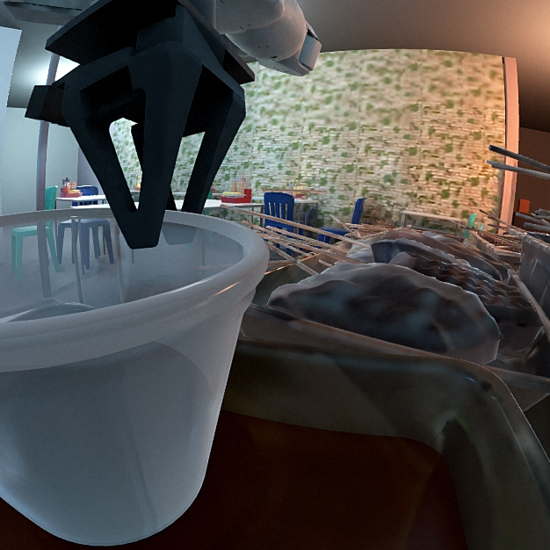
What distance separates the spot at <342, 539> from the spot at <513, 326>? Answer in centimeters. 19.6 centimeters.
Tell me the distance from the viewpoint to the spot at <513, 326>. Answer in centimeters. 18.8 centimeters.
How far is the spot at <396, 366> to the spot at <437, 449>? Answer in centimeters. 4.9 centimeters.
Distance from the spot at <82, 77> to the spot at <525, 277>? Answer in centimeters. 42.2 centimeters.
